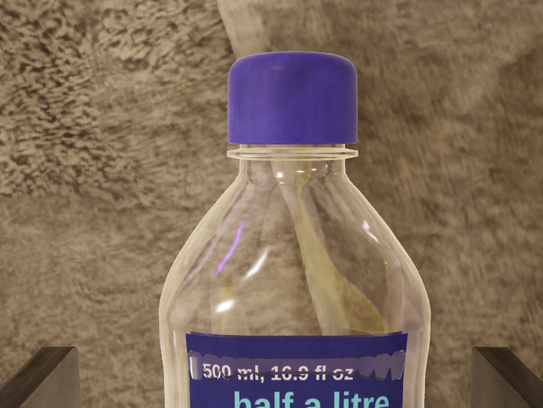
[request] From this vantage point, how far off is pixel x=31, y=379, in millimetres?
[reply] Around 102 millimetres.
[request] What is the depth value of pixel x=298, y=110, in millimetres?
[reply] Around 117 millimetres.
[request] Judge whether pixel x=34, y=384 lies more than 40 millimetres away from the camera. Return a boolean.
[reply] True
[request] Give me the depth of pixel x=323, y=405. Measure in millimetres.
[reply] Around 109 millimetres.
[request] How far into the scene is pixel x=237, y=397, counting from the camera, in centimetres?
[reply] Around 10.9 centimetres.
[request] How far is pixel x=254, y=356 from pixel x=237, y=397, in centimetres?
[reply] Around 0.9 centimetres.
